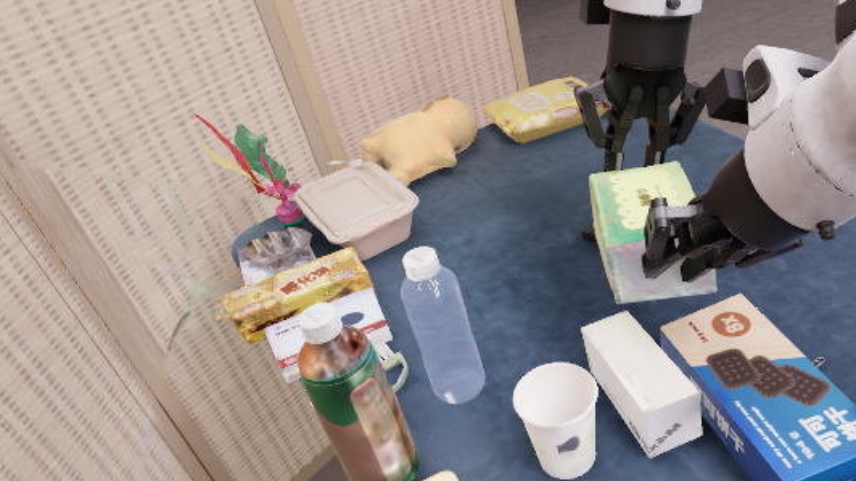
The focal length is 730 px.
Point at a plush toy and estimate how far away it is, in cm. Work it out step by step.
Location: (433, 145)
Opposite edges: (399, 117), (429, 172)
Size in pixels = √((429 - 399)² + (172 - 117)²) = 63 px
Actual size ≈ 9.5 cm
Distance = focal length × actual size / size in pixels = 730 × 9.5 / 63 = 110.1 cm
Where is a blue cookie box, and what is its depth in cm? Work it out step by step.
Location: (776, 407)
Opposite edges: (721, 439), (817, 368)
Size in pixels = √((817 - 721)² + (439 - 368)²) = 119 px
Actual size ≈ 10.7 cm
Distance = focal length × actual size / size in pixels = 730 × 10.7 / 119 = 65.6 cm
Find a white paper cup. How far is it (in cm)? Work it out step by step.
Location: (567, 394)
Opposite edges: (555, 363), (555, 477)
Size in pixels = 477 - 363 = 114 px
Actual size ≈ 10.2 cm
Distance = focal length × actual size / size in pixels = 730 × 10.2 / 114 = 65.3 cm
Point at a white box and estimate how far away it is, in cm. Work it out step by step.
Location: (646, 399)
Opposite edges: (603, 319), (685, 442)
Size in pixels = √((685 - 603)² + (442 - 319)²) = 148 px
Actual size ≈ 14.1 cm
Distance = focal length × actual size / size in pixels = 730 × 14.1 / 148 = 69.5 cm
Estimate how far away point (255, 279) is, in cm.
97.5
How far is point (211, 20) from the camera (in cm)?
116.1
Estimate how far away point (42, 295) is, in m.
1.058
